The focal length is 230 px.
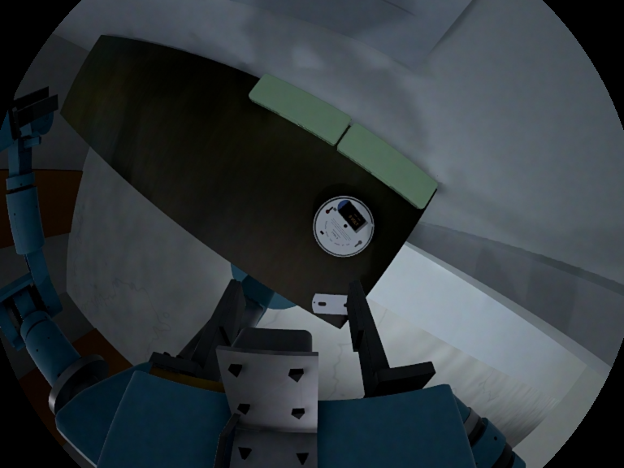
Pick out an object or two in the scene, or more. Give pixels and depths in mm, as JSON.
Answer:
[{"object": "light grey mounting plate", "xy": [339, 307], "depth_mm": 425}, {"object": "green plastic box", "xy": [288, 95], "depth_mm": 343}, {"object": "black battery", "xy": [358, 220], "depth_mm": 367}, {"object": "white smoke detector", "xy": [327, 226], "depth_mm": 370}]

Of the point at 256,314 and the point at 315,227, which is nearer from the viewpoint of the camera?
the point at 315,227

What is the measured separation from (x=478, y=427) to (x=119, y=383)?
485mm

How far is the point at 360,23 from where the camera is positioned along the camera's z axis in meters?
0.123

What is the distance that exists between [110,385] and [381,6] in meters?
0.552

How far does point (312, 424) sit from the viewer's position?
53mm

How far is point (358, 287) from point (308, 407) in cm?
9.4

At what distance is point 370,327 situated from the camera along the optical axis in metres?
0.110

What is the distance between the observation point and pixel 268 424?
0.053m

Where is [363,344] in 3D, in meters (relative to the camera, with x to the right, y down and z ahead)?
(0.027, 0.059, 0.108)

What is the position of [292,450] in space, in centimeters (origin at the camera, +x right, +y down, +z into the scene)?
(-0.6, 6.7, 4.7)

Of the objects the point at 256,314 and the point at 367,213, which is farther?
the point at 256,314

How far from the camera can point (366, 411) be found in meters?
0.061

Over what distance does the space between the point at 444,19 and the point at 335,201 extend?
300mm

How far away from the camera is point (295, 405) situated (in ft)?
0.170

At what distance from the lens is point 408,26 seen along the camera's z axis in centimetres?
10.1

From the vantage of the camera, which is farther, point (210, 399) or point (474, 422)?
point (474, 422)

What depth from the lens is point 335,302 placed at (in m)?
0.424
